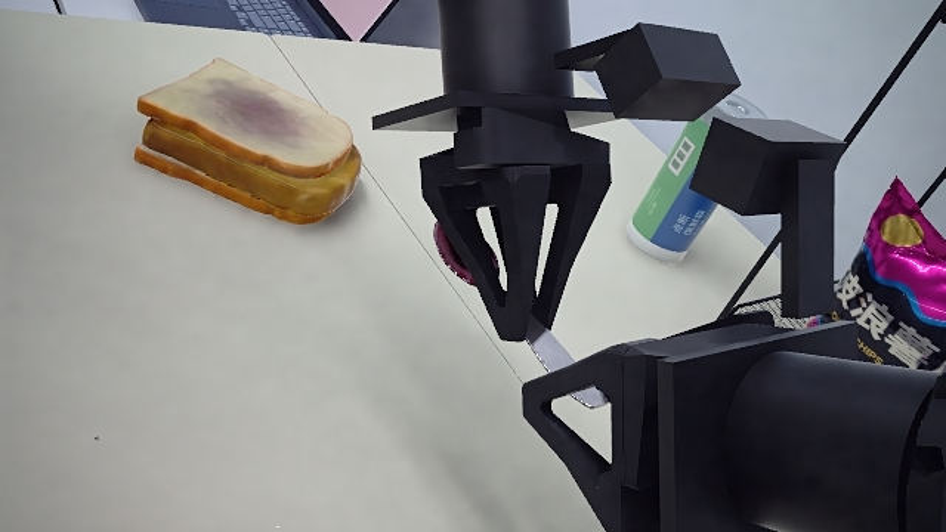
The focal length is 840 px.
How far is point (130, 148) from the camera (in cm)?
61.6
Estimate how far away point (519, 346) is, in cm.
59.7
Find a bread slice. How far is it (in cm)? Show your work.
Position in the image: (246, 118)
Edges: (174, 82), (344, 161)
Span in pixels = sqrt((344 - 174)^2 + (161 - 82)^2) = 187 px
Actual span ≈ 14.1 cm
Distance = focal length * actual span / span in pixels = 840 * 14.1 / 187 = 63.3 cm
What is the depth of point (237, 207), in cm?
60.6
